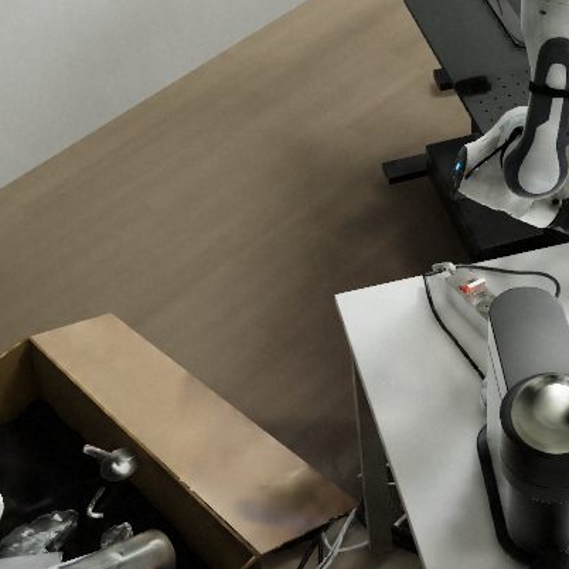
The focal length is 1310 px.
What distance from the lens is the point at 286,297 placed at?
3.286m

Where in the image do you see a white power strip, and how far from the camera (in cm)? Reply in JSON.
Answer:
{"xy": [469, 296], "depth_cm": 216.1}

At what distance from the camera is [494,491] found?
1.930 metres

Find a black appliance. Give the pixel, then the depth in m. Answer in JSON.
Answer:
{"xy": [558, 450], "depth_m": 1.618}

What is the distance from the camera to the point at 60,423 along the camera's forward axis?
2610 millimetres

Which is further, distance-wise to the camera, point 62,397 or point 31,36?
point 31,36

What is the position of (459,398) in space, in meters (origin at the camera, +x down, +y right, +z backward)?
(0.181, 0.277, -2.071)

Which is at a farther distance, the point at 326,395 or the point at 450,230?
the point at 450,230

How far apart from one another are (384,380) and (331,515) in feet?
1.034

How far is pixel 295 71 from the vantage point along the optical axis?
3.934 metres

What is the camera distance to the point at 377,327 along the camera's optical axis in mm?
2192

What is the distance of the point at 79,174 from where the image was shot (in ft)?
12.123

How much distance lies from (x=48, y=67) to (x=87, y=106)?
0.679ft

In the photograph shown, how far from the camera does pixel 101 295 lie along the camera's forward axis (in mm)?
3358

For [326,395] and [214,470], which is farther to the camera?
[326,395]

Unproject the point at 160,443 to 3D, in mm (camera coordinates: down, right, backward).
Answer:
(285, -221, -2368)

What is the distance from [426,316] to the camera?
2198 mm

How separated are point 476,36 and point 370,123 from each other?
106.9 centimetres

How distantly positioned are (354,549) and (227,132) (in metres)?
1.447
